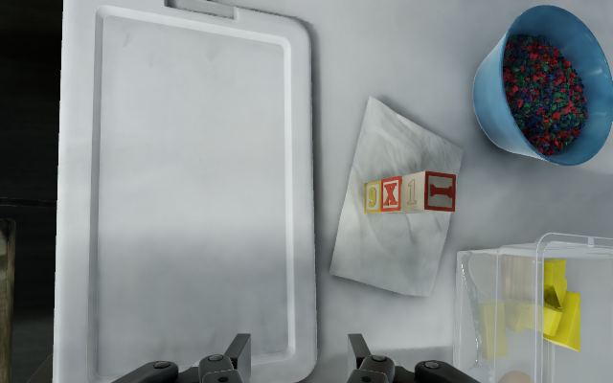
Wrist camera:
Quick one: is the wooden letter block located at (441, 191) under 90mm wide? Yes.
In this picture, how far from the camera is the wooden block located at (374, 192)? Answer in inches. 13.2in.
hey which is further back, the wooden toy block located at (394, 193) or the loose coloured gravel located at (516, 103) The loose coloured gravel.
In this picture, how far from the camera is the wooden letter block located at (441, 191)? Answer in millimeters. 276mm.
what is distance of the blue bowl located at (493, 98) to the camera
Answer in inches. 14.6in.
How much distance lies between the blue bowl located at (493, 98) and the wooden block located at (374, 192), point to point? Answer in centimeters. 16.6cm.
